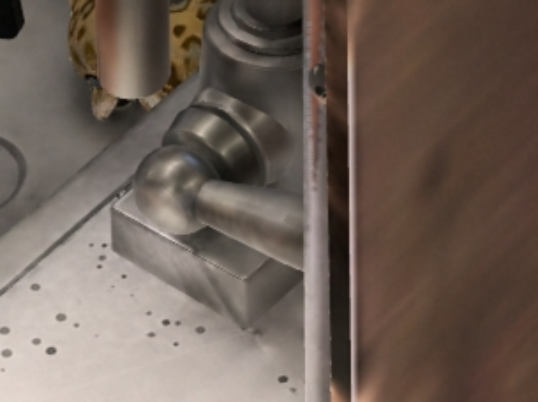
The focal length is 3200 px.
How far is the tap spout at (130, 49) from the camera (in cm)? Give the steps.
Real size ≈ 1.8 cm
Endpoints: (97, 49), (171, 49)
Apparent size = 171 − 97 = 74 px
Distance = focal length × real size ÷ apparent size = 3200 × 1.8 ÷ 74 = 77.8 cm
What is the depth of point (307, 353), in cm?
74.3
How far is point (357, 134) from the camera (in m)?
0.632
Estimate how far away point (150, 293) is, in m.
0.913
